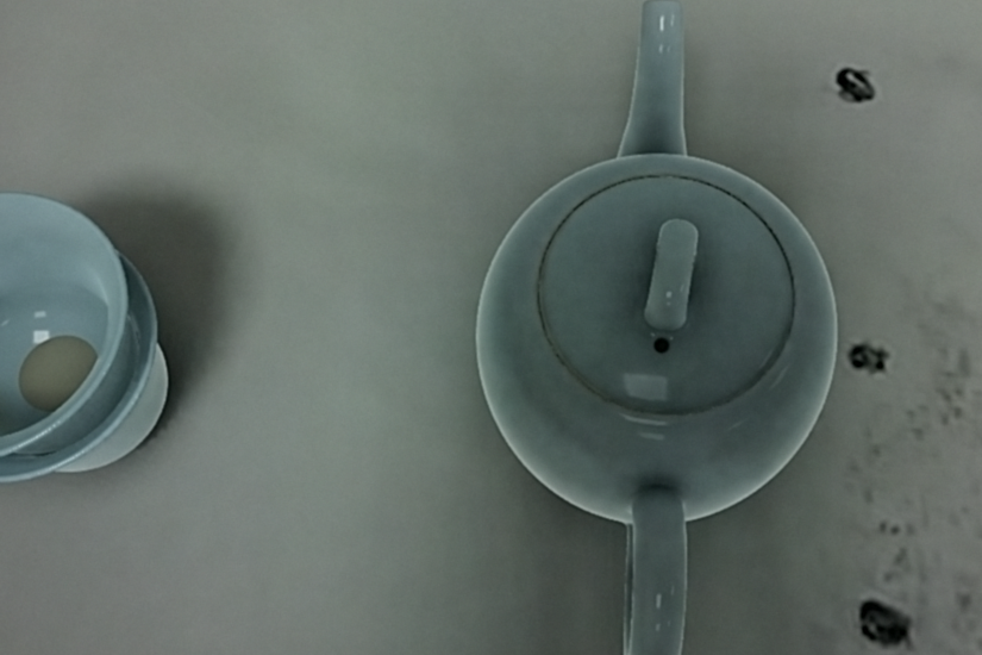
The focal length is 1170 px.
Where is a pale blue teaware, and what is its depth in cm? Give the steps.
Location: (633, 280)
Edges: (539, 295), (792, 295)
Apparent span = 792 - 539 = 253 px
True span ≈ 4.6 cm
Depth = focal length × true span / apparent span = 1170 × 4.6 / 253 = 21.3 cm
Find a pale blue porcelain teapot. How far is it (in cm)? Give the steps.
Location: (588, 462)
Edges: (496, 254), (811, 429)
Apparent span = √((811 - 496)² + (429 - 254)²) = 360 px
True span ≈ 6.7 cm
Depth = focal length × true span / apparent span = 1170 × 6.7 / 360 = 21.8 cm
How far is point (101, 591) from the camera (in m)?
0.266
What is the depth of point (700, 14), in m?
0.325
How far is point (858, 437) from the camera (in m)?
0.279
